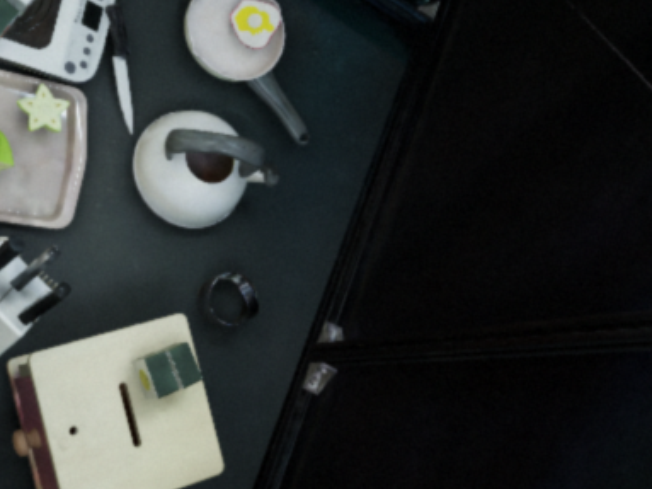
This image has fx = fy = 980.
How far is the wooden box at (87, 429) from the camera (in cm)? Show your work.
Physical size: about 17.6 cm
Edges: (15, 449), (207, 397)
Apparent size = sqrt((207 - 15)^2 + (449 - 397)^2) = 199 px
Depth = focal length * physical size / apparent size = 980 * 17.6 / 199 = 86.7 cm
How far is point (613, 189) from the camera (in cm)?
76.8
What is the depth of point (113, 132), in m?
1.022
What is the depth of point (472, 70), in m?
1.085
